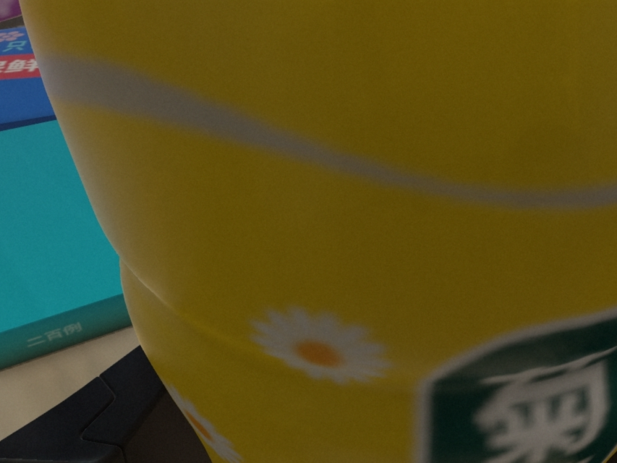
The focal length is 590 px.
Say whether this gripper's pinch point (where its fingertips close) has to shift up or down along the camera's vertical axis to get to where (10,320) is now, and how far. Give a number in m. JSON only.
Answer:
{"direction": "down", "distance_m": 0.023}

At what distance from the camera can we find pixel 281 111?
0.093ft

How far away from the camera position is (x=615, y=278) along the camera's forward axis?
0.034 meters

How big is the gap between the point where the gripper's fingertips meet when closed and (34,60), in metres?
0.444

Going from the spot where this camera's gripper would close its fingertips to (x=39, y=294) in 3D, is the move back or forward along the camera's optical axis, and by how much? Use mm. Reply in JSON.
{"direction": "forward", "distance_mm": 153}

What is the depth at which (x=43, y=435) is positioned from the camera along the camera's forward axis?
0.210 feet

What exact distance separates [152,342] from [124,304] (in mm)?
224

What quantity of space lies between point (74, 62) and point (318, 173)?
1.6 centimetres

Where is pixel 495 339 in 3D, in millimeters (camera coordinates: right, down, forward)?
(11, 7, 36)

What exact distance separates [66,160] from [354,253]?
0.359 metres

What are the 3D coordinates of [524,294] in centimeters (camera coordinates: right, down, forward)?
(1.2, 0.4, 3.3)

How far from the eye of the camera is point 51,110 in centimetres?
40.4

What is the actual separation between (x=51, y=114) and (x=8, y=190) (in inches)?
3.48

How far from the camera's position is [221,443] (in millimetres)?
54

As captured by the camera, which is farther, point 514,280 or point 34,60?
point 34,60

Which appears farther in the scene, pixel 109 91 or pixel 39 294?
pixel 39 294

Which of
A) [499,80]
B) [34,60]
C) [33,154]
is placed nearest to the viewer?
[499,80]

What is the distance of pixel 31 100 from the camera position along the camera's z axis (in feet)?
1.349

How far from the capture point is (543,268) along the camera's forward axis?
0.032 metres

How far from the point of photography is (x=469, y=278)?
3.3cm

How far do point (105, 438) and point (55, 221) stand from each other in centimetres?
27.1

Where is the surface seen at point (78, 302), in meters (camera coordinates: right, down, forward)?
(-0.099, 0.031, 0.260)

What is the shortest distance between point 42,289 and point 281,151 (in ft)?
0.876

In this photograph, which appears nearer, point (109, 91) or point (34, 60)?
point (109, 91)

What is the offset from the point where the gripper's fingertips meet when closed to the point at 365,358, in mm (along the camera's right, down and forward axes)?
(-6, -7, -75)

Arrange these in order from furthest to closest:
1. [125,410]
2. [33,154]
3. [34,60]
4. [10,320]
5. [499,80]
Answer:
[34,60] → [33,154] → [10,320] → [125,410] → [499,80]

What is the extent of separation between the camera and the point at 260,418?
4.7 cm
